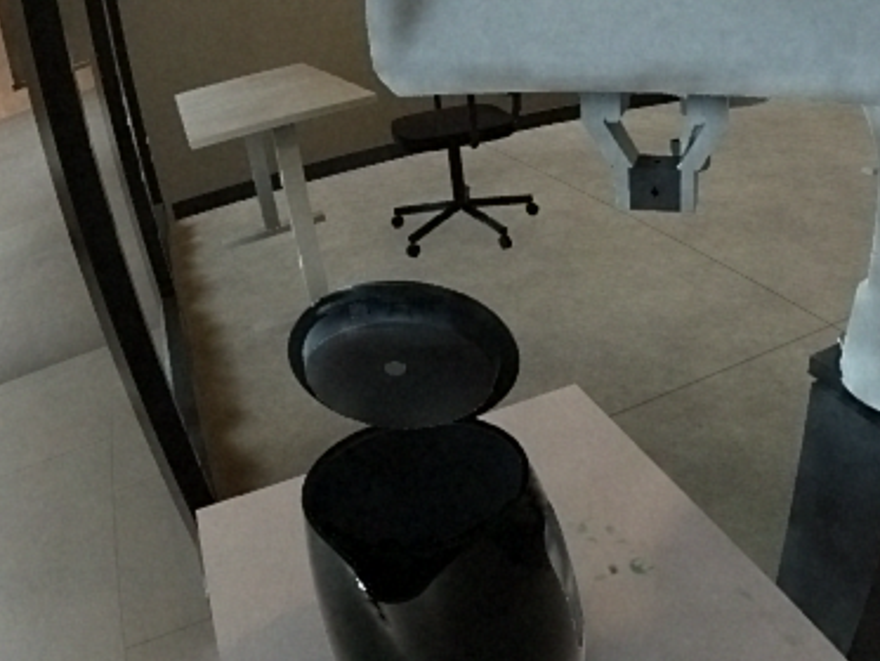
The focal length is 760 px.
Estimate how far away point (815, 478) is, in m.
0.80
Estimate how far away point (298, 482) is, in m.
0.69
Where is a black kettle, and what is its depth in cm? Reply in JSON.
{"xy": [421, 508], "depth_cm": 49.0}
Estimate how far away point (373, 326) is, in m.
0.32
